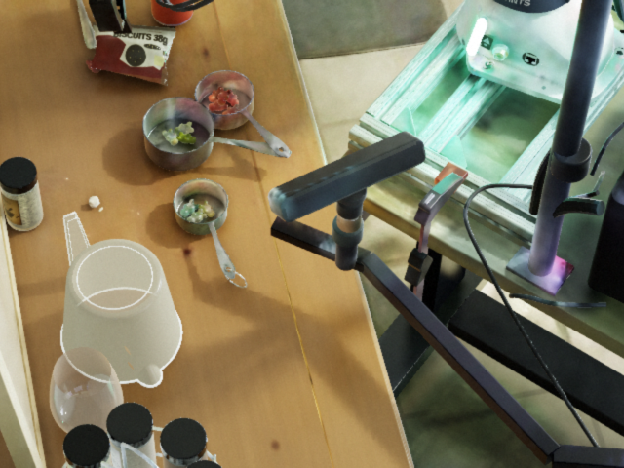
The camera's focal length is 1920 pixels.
> How far away does the plastic pitcher at (x=113, y=315) sit from the point where this was shot?
[A] 16.8 m
[B] 8.3 m
[C] 2.0 m
[D] 4.1 m
[C]
> Quick one: depth of the large measuring cup at (x=189, y=157)?
[A] 1.1 m
[B] 2.3 m
[C] 0.6 m
[D] 0.3 m
[B]
> Determine whether the spot at pixel (x=515, y=257) or the spot at pixel (x=115, y=444) is closer to the camera.
[A] the spot at pixel (x=515, y=257)
[B] the spot at pixel (x=115, y=444)
[B]
> Where along the depth axis is the snack packet at (x=140, y=53), counting from the camera?
[A] 1.6 m
[B] 2.3 m
[B]
> distance camera the small measuring cup at (x=201, y=185)
[A] 4.7 m
[B] 2.3 m
[C] 10.0 m
[D] 21.1 m
[B]
> Please report the distance between the lens and the spot at pixel (x=342, y=300).
[A] 2.2 m
[B] 3.2 m
[A]
> Estimate the distance that separates the large measuring cup at (x=189, y=157) and the plastic pitcher at (x=113, y=315).
[A] 0.5 m
[B] 0.3 m
[C] 0.8 m
[D] 0.2 m
[B]
